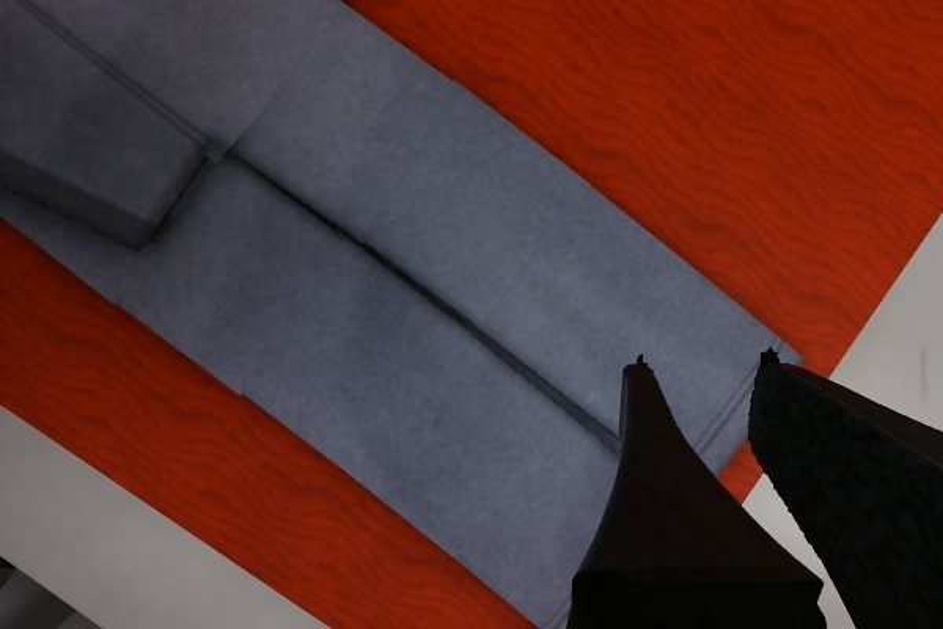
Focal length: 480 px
TCP lateral offset to the spot at [143, 76]:
Left 8.1 inches.
TCP lateral offset to the spot at [44, 393]:
Left 10.2 inches.
viewer distance to the spot at [687, 21]:
9.4 inches.
wrist image vertical delta from the gripper axis to the spot at [143, 76]:
Up 2.7 inches.
the spot at [44, 393] ahead of fingertips along the gripper's pointing direction:
3.4 inches.
